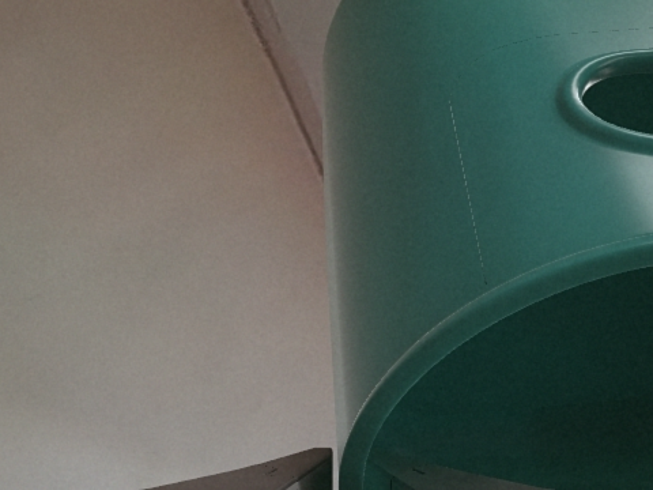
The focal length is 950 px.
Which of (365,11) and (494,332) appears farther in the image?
(494,332)

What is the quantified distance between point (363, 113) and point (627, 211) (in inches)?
2.90

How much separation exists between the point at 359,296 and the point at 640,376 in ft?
0.785

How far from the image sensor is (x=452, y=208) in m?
0.147

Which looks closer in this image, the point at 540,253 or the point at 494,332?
the point at 540,253

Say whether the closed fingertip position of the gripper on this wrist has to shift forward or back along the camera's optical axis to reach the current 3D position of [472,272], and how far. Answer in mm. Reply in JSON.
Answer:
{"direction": "back", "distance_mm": 68}

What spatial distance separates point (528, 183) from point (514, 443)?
25.8 centimetres

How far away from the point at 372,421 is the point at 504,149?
0.154ft

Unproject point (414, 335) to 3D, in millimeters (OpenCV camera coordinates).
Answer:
(13, 13, 137)

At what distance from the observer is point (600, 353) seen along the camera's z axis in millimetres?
355

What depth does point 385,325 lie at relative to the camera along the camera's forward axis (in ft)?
0.478

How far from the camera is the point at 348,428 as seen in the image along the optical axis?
154mm

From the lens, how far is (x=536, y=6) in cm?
18.1

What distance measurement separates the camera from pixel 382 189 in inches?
6.58

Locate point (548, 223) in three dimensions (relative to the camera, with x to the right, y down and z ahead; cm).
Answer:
(3.1, -0.3, 13.2)

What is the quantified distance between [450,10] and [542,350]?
0.627 ft

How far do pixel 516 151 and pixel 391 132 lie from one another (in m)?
0.034

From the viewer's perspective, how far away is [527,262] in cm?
12.9

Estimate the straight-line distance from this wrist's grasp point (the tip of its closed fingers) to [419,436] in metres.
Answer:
0.179

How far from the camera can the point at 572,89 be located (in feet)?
0.500

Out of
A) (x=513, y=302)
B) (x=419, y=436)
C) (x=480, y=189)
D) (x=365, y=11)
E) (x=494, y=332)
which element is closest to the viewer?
(x=513, y=302)

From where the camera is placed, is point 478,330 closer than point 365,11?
Yes

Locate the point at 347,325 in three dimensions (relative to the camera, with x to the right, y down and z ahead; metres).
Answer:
(0.004, 0.014, 0.165)

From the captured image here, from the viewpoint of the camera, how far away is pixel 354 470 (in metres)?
0.148

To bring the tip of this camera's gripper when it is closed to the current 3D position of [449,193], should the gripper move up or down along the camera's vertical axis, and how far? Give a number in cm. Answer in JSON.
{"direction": "up", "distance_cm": 5.5}

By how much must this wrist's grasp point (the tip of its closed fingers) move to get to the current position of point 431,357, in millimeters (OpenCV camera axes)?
(10, -31, -71)

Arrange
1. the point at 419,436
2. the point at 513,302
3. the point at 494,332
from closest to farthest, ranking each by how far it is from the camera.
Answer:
the point at 513,302, the point at 494,332, the point at 419,436
